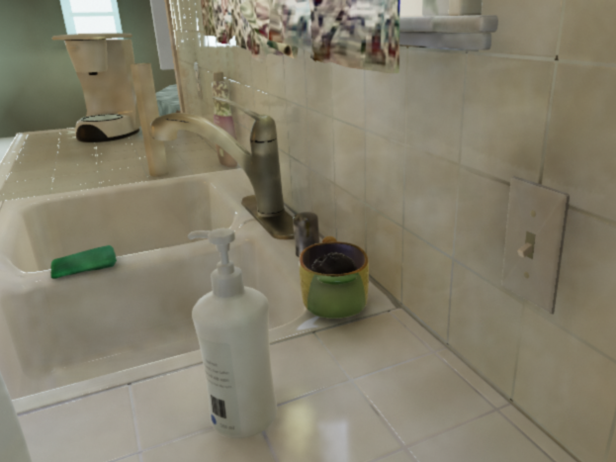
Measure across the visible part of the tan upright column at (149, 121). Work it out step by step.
True span ≈ 27.9 cm
Edge pixels: (140, 63), (159, 175)
Span in pixels = √((159 - 140)² + (175 - 63)²) = 114 px
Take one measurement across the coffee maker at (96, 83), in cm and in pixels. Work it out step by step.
True span ≈ 34.3 cm
Edge pixels: (92, 33), (102, 142)
Span in pixels = √((102 - 92)² + (142 - 33)²) = 109 px
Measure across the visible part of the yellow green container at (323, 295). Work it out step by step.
True span ≈ 9.2 cm
Edge pixels: (299, 277), (368, 277)
Span in pixels = 368 - 299 = 69 px
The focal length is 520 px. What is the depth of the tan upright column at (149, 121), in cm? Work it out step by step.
Depth = focal length × true span / span in pixels = 520 × 27.9 / 114 = 127.3 cm
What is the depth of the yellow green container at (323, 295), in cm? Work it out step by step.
Depth = focal length × true span / span in pixels = 520 × 9.2 / 69 = 69.3 cm
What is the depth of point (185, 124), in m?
0.999
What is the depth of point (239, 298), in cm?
46.3
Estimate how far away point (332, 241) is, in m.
0.751
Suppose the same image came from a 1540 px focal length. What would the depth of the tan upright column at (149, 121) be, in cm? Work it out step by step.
Depth = focal length × true span / span in pixels = 1540 × 27.9 / 114 = 376.9 cm
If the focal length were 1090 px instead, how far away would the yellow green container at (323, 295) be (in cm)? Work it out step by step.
Depth = focal length × true span / span in pixels = 1090 × 9.2 / 69 = 145.3 cm
